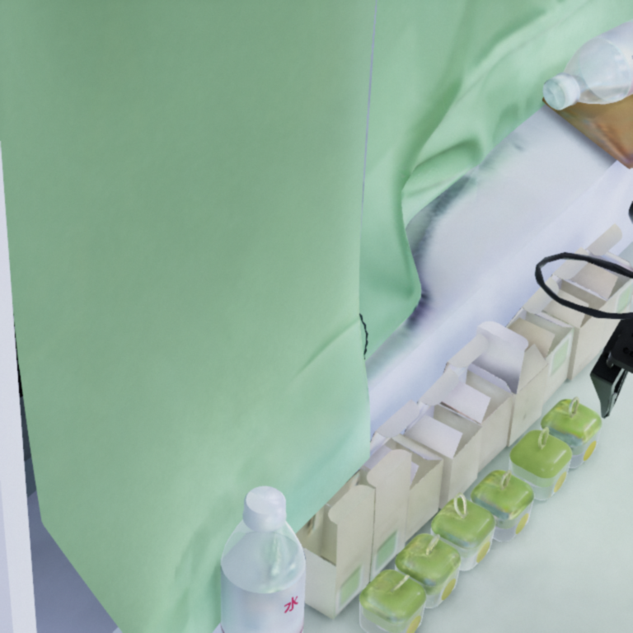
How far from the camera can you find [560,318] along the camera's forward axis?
1975mm

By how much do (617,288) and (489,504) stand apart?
0.316 m

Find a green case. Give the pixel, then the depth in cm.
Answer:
[501,500], 183.5 cm

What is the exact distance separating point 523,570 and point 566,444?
12.5cm

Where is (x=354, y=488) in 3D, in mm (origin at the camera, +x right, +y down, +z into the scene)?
(31, 138, 1742)

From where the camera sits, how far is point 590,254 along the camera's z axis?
6.718 ft

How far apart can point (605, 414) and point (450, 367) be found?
0.465 feet

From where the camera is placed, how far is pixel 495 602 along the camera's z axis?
1808 mm

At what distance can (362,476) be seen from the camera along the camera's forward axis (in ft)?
6.007

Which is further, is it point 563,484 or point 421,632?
point 563,484

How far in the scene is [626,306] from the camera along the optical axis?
2.045m

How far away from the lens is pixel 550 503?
1895 mm

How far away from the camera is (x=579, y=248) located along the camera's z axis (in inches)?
77.85

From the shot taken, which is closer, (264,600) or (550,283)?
(264,600)

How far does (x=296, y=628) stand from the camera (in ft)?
5.465

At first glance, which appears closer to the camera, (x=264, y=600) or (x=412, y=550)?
(x=264, y=600)

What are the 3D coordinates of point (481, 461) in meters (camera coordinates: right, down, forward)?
(0.145, 0.127, 1.912)

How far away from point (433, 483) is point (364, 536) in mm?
107
